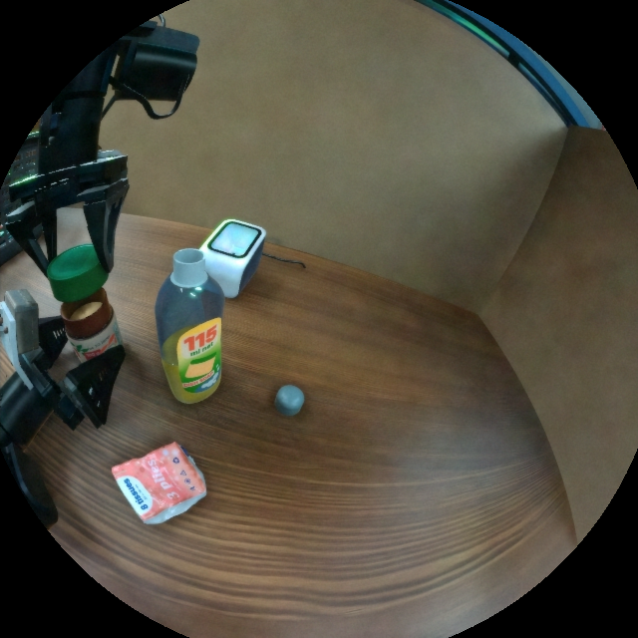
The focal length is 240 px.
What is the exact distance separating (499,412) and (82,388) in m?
0.619

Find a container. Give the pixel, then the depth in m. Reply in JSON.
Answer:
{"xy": [181, 313], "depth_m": 0.140}

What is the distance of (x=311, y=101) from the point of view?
13.91 inches

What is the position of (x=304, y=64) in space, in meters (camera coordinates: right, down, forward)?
(-0.031, -0.538, 0.291)

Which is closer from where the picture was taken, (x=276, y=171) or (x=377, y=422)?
(x=377, y=422)

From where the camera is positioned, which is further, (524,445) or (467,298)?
(467,298)

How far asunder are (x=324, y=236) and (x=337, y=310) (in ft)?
0.766

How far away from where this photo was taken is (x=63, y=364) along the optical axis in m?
0.164

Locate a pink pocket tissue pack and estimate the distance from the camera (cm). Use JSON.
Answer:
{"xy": [152, 483], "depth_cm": 12.4}

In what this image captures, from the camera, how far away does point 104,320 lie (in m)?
0.171

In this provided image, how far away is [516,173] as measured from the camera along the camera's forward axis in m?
0.398

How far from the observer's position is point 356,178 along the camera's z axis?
0.471 meters

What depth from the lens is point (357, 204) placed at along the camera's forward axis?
51.2 centimetres

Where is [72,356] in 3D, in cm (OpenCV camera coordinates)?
(-30.9, 4.7, 17.8)

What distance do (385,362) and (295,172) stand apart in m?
0.441

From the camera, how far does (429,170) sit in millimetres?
442

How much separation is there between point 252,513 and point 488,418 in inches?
16.28

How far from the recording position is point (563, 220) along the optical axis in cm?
35.7

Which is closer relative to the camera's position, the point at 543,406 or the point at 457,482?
the point at 457,482
